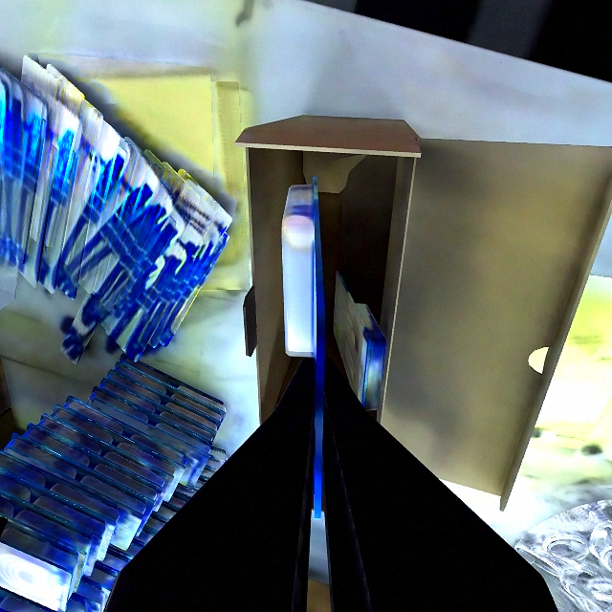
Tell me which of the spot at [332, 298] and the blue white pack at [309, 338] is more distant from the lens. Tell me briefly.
The spot at [332, 298] is the farther one.
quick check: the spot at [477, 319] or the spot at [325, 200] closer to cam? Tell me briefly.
The spot at [477, 319] is closer.
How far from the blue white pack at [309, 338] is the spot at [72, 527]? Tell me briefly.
322 millimetres or so.
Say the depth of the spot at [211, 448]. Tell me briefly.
Somewhere near 558 millimetres.
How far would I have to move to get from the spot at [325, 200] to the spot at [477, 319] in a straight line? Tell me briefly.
approx 205 millimetres
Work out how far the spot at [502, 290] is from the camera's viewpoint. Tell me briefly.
206 millimetres or so.
